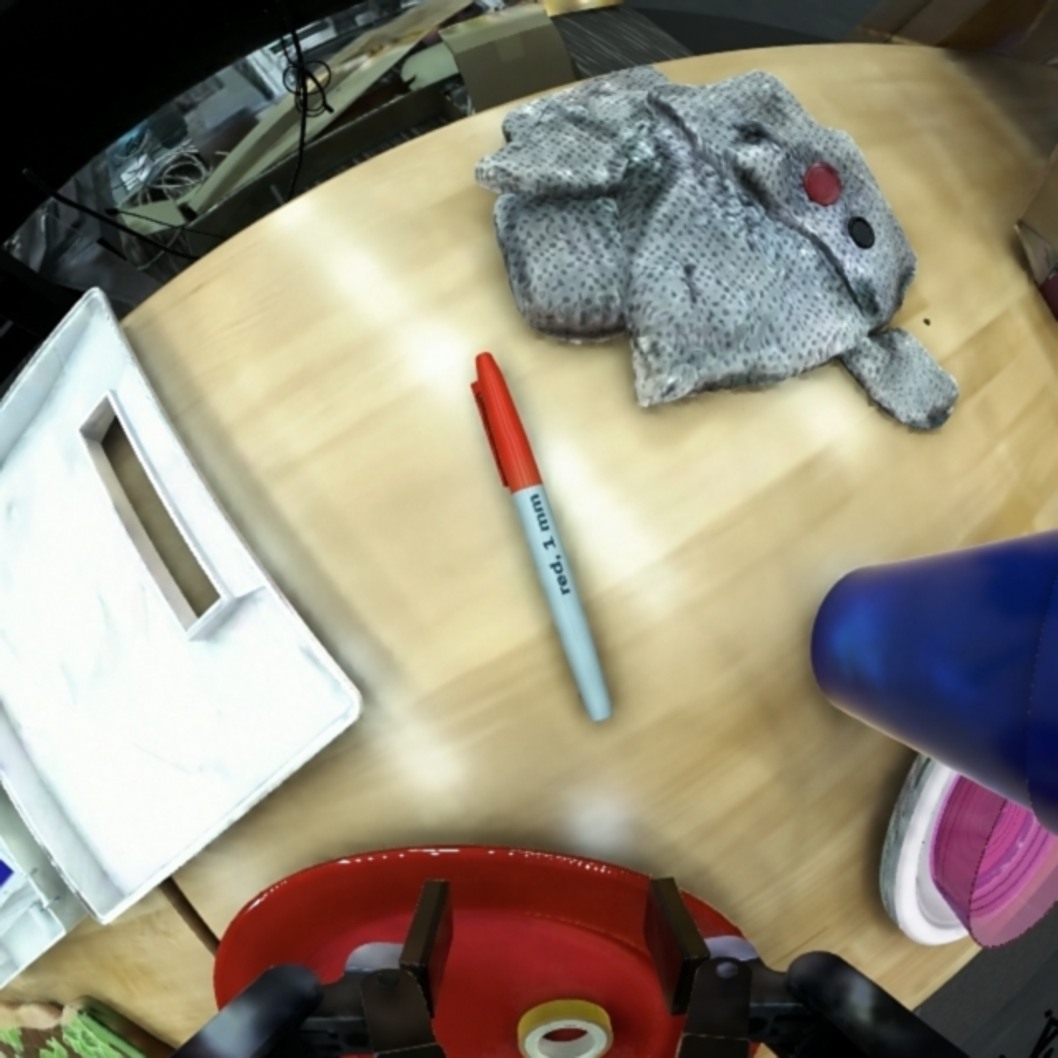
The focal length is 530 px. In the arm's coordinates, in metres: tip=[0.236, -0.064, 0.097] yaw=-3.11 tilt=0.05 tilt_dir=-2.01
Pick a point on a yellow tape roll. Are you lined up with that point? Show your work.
Yellow tape roll: at (600, 1040)
Spot straight below the gripper: (540, 812)
Offset right in the picture ~ 0.028 m
Offset up in the picture ~ -0.122 m
Picture right, in the arm's axes = (cos(yaw), sin(yaw)) = (cos(-3.11), sin(-3.11)) = (-1.000, -0.032)
Picture up, in the arm's axes = (-sin(yaw), cos(yaw)) = (0.032, -1.000)
Move = offset right * picture right + offset up * picture up = 0.028 * (-1.000, -0.032) + (-0.122) * (0.032, -1.000) = (-0.032, 0.121) m
Goal = tip + move = (0.236, -0.064) + (-0.032, 0.121) = (0.204, 0.057) m
Length of the move = sqrt((-0.032)**2 + 0.121**2) = 0.125 m
Lined up (within 0.02 m)? 0.125 >= 0.02, so no
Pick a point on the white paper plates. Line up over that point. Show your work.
White paper plates: at (895, 827)
Spot straight below the gripper: (540, 812)
Offset right in the picture ~ 0.158 m
Offset up in the picture ~ -0.023 m
Picture right, in the arm's axes = (cos(yaw), sin(yaw)) = (cos(-3.11), sin(-3.11)) = (-1.000, -0.032)
Picture up, in the arm's axes = (-sin(yaw), cos(yaw)) = (0.032, -1.000)
Move = offset right * picture right + offset up * picture up = 0.158 * (-1.000, -0.032) + (-0.023) * (0.032, -1.000) = (-0.159, 0.018) m
Goal = tip + move = (0.236, -0.064) + (-0.159, 0.018) = (0.077, -0.046) m
Length of the move = sqrt((-0.159)**2 + 0.018**2) = 0.160 m
Lined up already (within 0.02 m)? 0.160 >= 0.02, so no
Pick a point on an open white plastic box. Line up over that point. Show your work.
Open white plastic box: at (154, 691)
Spot straight below the gripper: (540, 812)
Offset right in the picture ~ -0.167 m
Offset up in the picture ~ 0.038 m
Picture right, in the arm's axes = (cos(yaw), sin(yaw)) = (cos(-3.11), sin(-3.11)) = (-1.000, -0.032)
Picture up, in the arm's axes = (-sin(yaw), cos(yaw)) = (0.032, -1.000)
Move = offset right * picture right + offset up * picture up = -0.167 * (-1.000, -0.032) + 0.038 * (0.032, -1.000) = (0.168, -0.033) m
Goal = tip + move = (0.236, -0.064) + (0.168, -0.033) = (0.404, -0.097) m
Length of the move = sqrt(0.168**2 + (-0.033)**2) = 0.171 m
Lined up already (within 0.02 m)? 0.171 >= 0.02, so no
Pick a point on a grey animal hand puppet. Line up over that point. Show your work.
Grey animal hand puppet: at (710, 230)
Spot straight below the gripper: (540, 812)
Offset right in the picture ~ 0.065 m
Offset up in the picture ~ 0.227 m
Picture right, in the arm's axes = (cos(yaw), sin(yaw)) = (cos(-3.11), sin(-3.11)) = (-1.000, -0.032)
Picture up, in the arm's axes = (-sin(yaw), cos(yaw)) = (0.032, -1.000)
Move = offset right * picture right + offset up * picture up = 0.065 * (-1.000, -0.032) + 0.227 * (0.032, -1.000) = (-0.058, -0.229) m
Goal = tip + move = (0.236, -0.064) + (-0.058, -0.229) = (0.178, -0.293) m
Length of the move = sqrt((-0.058)**2 + (-0.229)**2) = 0.236 m
Lined up already (within 0.02 m)? 0.236 >= 0.02, so no
